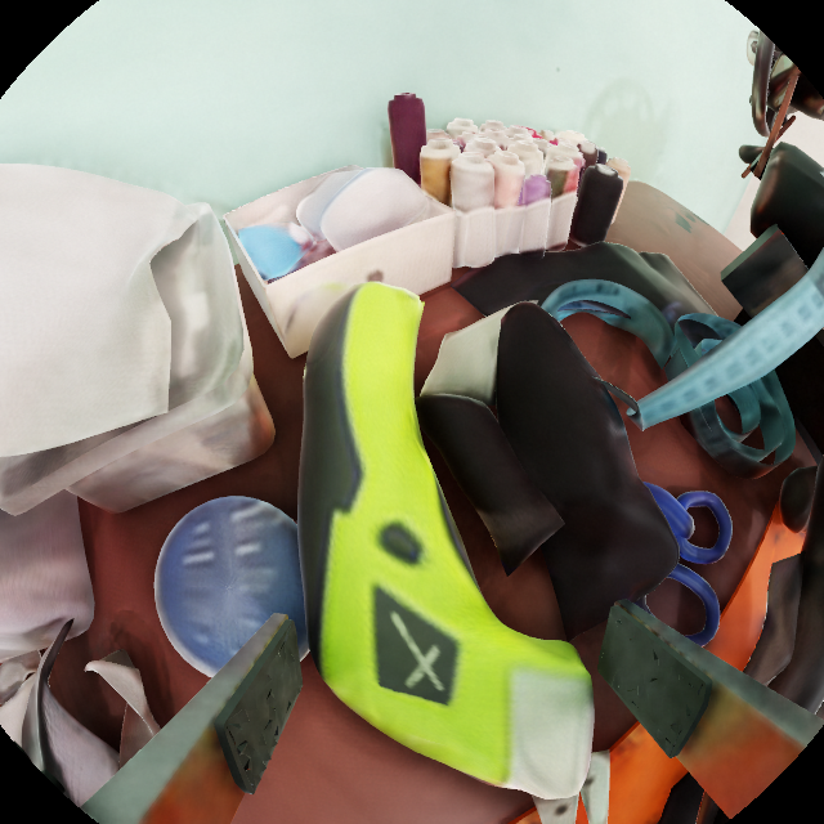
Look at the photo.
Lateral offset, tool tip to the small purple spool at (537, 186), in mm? Right: 58 millimetres
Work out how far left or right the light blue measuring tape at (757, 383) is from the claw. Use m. Right: 0.190 metres
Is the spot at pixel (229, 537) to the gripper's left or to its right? Left
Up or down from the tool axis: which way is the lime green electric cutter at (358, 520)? Up
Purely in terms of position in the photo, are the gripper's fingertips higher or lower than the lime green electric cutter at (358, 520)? Lower
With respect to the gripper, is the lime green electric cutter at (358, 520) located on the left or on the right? Left
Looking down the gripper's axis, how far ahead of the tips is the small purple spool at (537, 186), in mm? 73 millimetres
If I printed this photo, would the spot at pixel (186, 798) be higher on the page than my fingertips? No
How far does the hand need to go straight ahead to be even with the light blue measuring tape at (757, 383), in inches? 2.1 inches
